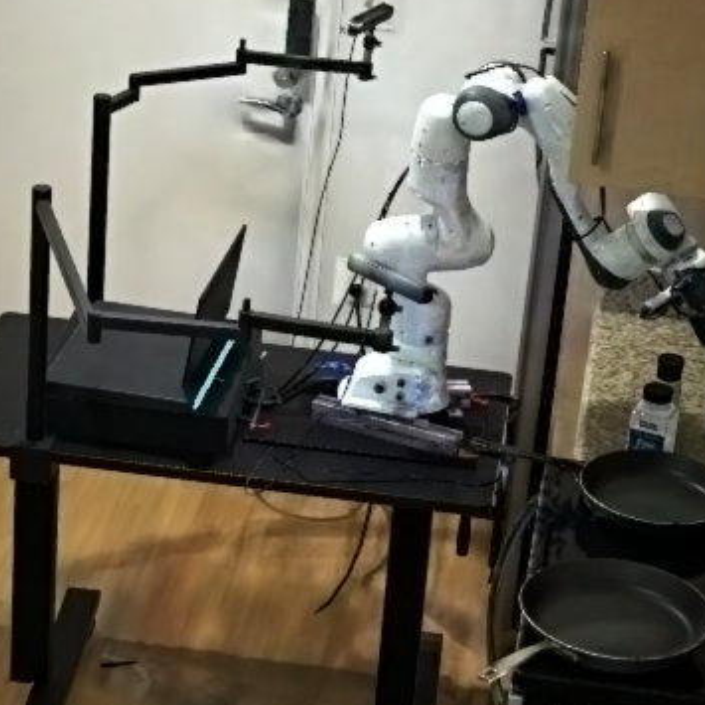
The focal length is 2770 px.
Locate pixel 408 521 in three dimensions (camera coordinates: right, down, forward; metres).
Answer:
(0.112, 0.339, 5.549)

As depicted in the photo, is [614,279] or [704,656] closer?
[704,656]

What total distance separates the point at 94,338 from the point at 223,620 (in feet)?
6.023

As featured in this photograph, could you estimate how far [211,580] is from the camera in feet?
21.231

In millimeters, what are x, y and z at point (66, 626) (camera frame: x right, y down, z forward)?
(-623, 597, 6033)

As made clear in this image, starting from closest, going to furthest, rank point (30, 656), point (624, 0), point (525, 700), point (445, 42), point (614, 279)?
point (525, 700) → point (624, 0) → point (614, 279) → point (30, 656) → point (445, 42)

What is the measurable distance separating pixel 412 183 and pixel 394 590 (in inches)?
35.25

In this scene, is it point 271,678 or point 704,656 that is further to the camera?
point 271,678

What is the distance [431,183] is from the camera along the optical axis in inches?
204.49

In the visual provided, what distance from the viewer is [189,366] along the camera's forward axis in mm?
5265

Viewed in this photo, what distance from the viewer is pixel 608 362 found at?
5.560 meters

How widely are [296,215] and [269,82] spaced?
0.341 m

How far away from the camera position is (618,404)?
539.2 cm

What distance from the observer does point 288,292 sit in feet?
22.240

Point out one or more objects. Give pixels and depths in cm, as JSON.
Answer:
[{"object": "plastic bottle", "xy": [662, 420], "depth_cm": 506.4}, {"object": "black frying pan", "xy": [668, 501], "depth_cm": 489.9}]

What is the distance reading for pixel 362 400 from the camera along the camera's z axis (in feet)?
17.741

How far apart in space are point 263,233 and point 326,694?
1.237 m

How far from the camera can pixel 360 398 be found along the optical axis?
5.409 metres
